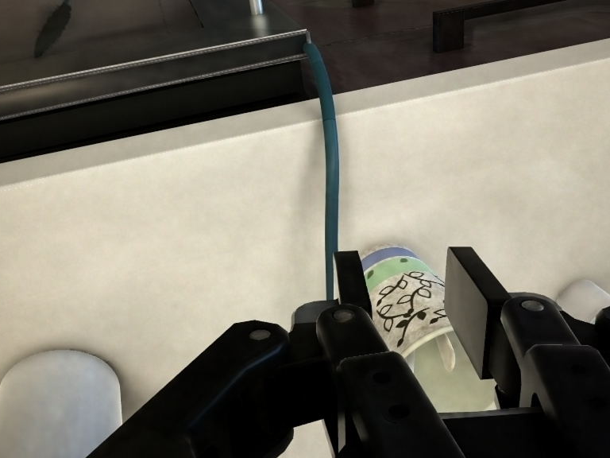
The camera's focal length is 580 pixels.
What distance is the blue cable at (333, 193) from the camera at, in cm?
About 34.6 cm.

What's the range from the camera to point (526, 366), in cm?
About 10.7 cm.

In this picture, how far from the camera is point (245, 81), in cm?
About 39.1 cm.

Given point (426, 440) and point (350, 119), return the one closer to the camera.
Point (426, 440).

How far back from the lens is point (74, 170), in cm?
About 33.9 cm.

